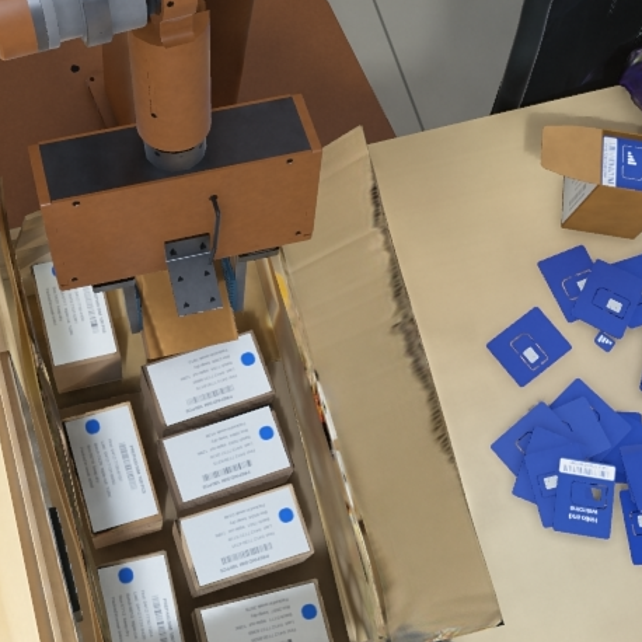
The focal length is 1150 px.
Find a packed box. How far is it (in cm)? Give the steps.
Pixel: (274, 545)
Edges: (181, 559), (304, 519)
Apparent size = √((304 - 181)² + (559 - 519)²) = 129 px
Physical size ≈ 8.7 cm
Distance = focal length × physical size / apparent size = 1150 × 8.7 / 129 = 77.6 cm
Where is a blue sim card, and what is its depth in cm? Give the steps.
Pixel: (585, 313)
Edges: (583, 287), (634, 311)
Apparent size = √((634 - 583)² + (311 - 287)²) = 56 px
Physical size ≈ 4.4 cm
Distance = focal length × physical size / apparent size = 1150 × 4.4 / 56 = 90.4 cm
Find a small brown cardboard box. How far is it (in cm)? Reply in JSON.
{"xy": [597, 201], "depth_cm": 87.6}
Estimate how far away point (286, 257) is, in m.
0.79
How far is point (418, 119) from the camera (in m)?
1.88
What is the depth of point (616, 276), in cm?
91.6
